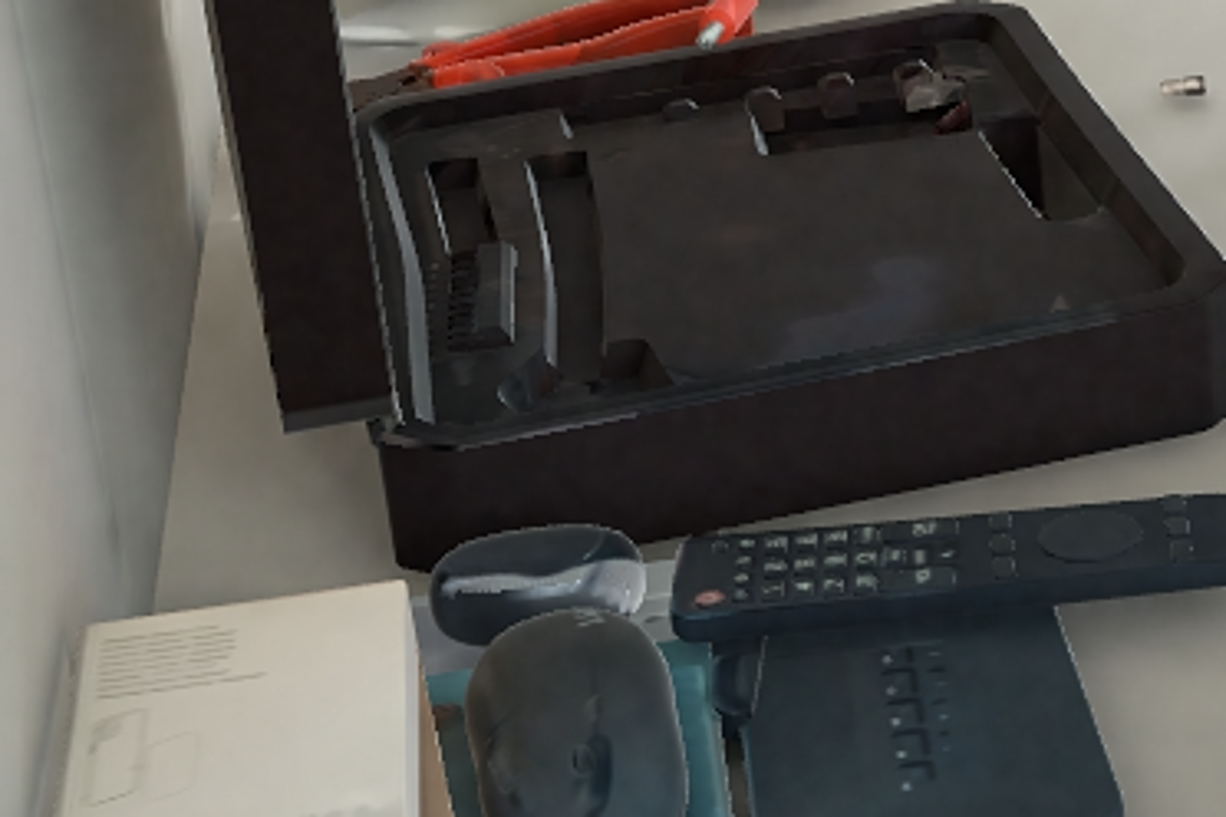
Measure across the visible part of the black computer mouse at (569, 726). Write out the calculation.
Real size ≈ 5.8 cm
Edges: (465, 726), (678, 726)
Size in pixels = 678 − 465 = 213 px
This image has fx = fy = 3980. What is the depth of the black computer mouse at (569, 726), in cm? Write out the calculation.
Distance = focal length × real size / size in pixels = 3980 × 5.8 / 213 = 108.4 cm
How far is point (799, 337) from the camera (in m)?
1.242
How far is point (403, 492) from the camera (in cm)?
118.9
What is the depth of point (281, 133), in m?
1.139
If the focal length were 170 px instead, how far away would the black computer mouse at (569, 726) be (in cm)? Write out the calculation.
Distance = focal length × real size / size in pixels = 170 × 5.8 / 213 = 4.6 cm
